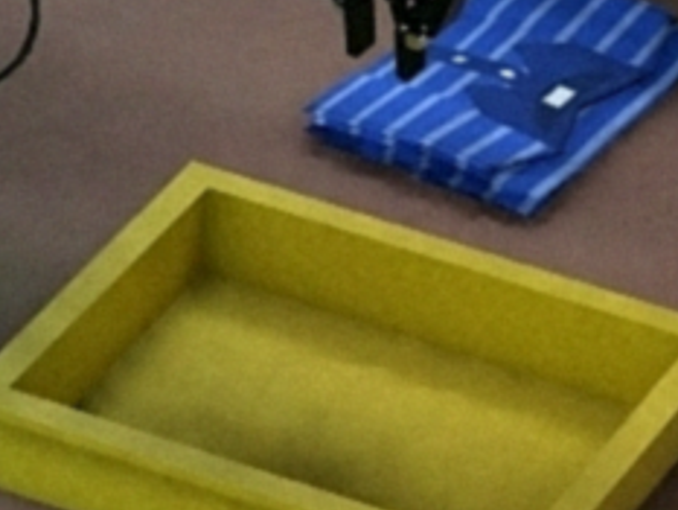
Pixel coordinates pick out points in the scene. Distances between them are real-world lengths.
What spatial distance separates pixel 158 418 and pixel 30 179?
28.1cm

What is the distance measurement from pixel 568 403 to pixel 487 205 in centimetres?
23.1

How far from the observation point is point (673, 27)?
4.67 meters

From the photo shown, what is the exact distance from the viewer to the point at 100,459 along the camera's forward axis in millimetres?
4169

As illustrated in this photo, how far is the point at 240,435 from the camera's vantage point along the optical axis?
4268mm

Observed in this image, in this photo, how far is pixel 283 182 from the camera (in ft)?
14.82

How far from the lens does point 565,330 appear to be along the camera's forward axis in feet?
14.13

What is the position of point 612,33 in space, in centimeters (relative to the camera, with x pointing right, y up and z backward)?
(17.8, 14.4, -464.7)

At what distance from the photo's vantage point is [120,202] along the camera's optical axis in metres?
4.49

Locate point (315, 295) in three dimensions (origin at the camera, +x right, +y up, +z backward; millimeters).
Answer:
(-14, -25, -4383)

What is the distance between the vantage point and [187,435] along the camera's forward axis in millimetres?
4265

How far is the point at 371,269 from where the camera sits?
4353mm

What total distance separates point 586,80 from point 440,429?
0.40m
